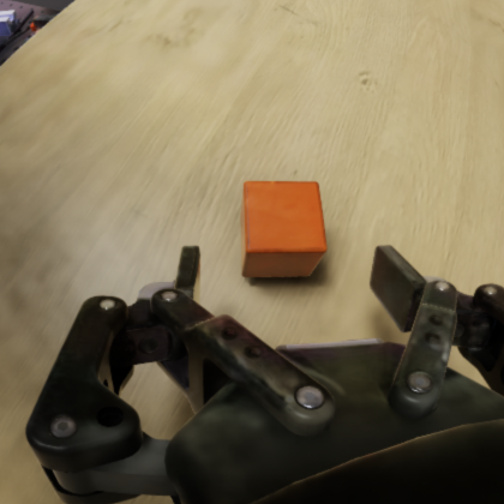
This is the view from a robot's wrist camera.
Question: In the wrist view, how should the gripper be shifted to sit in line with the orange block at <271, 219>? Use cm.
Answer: left: 0.5cm, then up: 1.1cm

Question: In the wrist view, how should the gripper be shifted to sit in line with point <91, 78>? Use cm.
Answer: left: 13.0cm, then up: 8.0cm

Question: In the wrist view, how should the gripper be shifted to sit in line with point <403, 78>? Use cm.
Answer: right: 12.6cm, then up: 8.6cm

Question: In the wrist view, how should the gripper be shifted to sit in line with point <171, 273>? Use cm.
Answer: left: 5.7cm, then down: 2.8cm

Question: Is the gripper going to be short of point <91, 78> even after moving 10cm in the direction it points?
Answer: yes

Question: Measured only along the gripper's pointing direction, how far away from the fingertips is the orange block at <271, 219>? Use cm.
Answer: about 1.8cm

